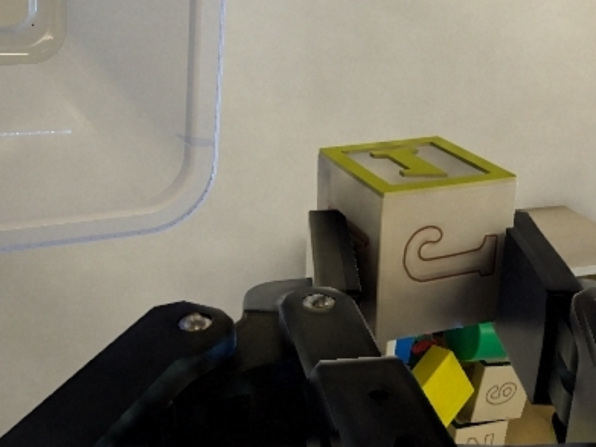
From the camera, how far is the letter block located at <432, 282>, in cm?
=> 15.7
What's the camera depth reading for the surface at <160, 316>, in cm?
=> 12.1
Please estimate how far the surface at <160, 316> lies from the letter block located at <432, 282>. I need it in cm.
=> 5.7
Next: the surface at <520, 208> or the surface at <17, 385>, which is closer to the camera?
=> surface at <17, 385>
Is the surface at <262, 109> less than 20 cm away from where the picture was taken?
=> no
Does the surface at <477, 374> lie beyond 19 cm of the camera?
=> yes
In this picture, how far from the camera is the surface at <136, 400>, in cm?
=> 10.2
